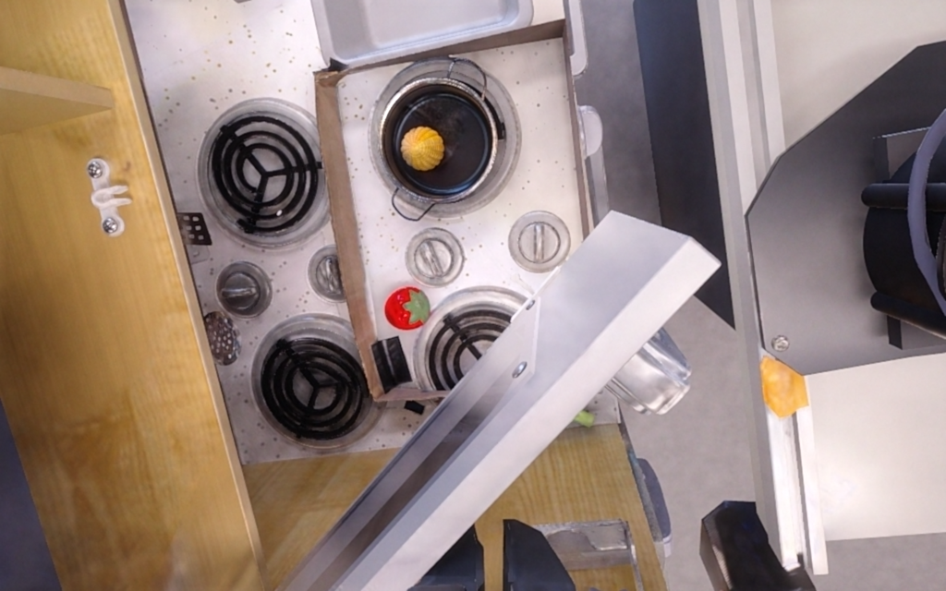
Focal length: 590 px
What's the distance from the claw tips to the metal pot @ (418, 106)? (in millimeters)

About 407 millimeters

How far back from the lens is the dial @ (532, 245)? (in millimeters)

About 515 millimeters

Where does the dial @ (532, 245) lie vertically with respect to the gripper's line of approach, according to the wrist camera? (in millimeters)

Up 76 millimeters

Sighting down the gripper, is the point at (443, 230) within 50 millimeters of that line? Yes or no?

No

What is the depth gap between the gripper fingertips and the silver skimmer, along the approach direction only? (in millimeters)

About 337 millimeters

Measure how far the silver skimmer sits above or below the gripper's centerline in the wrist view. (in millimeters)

Up 12 millimeters

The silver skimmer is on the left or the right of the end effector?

Left

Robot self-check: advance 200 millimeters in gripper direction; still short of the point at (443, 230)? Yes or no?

Yes

